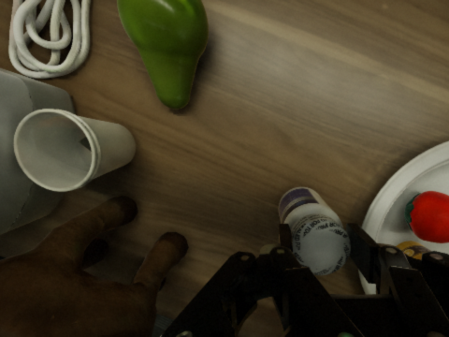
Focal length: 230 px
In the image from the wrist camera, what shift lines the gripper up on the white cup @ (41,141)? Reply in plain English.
Shift it 21.8 cm to the left and 6.6 cm up.
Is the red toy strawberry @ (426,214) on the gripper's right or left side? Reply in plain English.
Right!
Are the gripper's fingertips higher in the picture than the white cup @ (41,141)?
No.
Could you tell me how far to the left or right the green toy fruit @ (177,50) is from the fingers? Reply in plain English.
About 10.4 cm to the left.
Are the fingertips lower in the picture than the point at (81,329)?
No.
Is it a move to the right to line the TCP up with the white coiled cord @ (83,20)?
no
